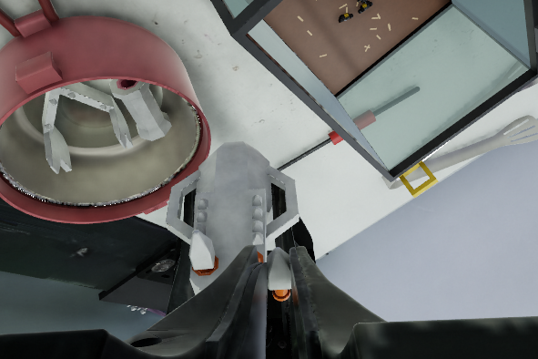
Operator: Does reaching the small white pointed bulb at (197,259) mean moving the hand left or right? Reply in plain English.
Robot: That's left.
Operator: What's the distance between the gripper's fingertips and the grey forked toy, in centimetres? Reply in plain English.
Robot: About 24.1 centimeters straight-line.
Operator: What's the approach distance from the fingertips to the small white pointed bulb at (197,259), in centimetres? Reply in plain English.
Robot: Around 1.5 centimeters forward.
